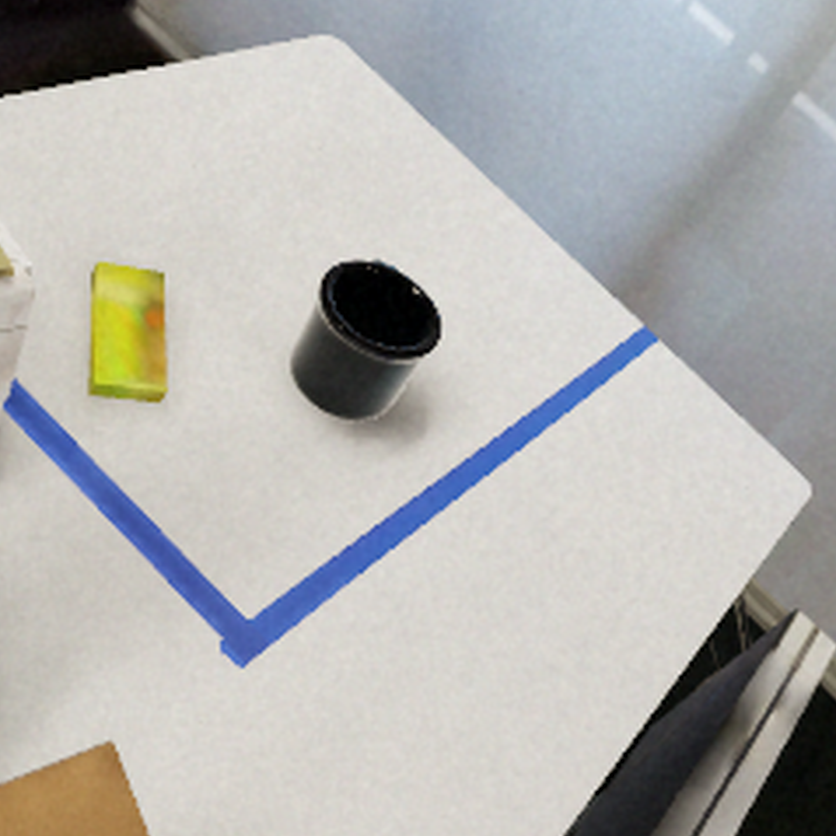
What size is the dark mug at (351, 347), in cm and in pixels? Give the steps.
Real span ≈ 13.0 cm
Edges: (311, 402), (405, 276)
Apparent span = √((405 − 311)² + (402 − 276)²) = 157 px
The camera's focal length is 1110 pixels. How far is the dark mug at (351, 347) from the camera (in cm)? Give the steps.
Distance = focal length × real span / apparent span = 1110 × 13.0 / 157 = 91.9 cm
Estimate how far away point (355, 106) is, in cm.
121.6
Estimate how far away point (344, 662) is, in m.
0.781
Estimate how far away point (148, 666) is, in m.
0.708
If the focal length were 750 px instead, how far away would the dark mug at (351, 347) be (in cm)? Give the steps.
Distance = focal length × real span / apparent span = 750 × 13.0 / 157 = 62.1 cm
